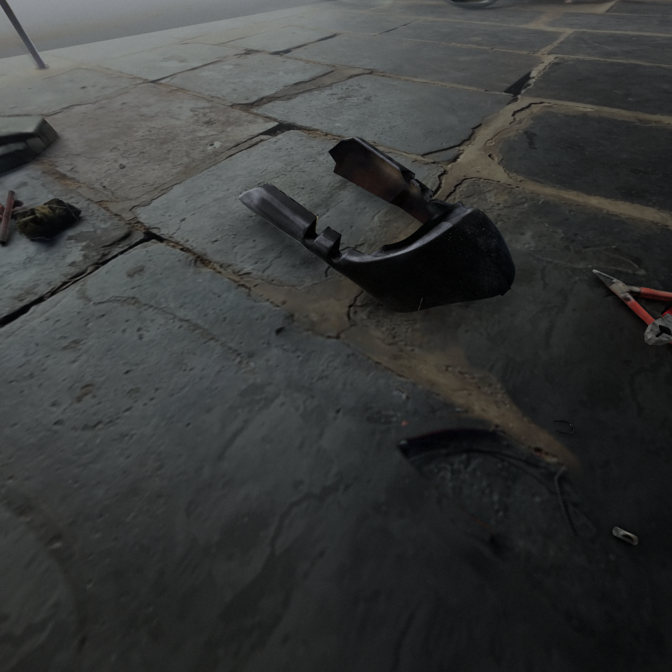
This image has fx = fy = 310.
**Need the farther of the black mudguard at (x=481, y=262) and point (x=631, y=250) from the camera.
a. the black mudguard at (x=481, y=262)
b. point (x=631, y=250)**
b.

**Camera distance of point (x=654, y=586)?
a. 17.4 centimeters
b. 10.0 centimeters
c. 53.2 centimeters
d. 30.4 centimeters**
d.

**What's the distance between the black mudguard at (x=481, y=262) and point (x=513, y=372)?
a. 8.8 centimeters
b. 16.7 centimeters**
b.

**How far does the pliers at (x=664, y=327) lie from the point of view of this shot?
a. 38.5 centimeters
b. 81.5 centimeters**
a.

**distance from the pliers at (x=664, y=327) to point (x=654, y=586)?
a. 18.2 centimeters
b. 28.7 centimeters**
b.

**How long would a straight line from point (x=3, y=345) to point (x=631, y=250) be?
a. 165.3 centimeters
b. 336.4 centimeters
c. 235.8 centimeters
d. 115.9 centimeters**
d.

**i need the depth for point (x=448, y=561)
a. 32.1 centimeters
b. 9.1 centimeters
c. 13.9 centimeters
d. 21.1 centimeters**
a.

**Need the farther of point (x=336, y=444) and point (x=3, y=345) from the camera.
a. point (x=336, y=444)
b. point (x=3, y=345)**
b.

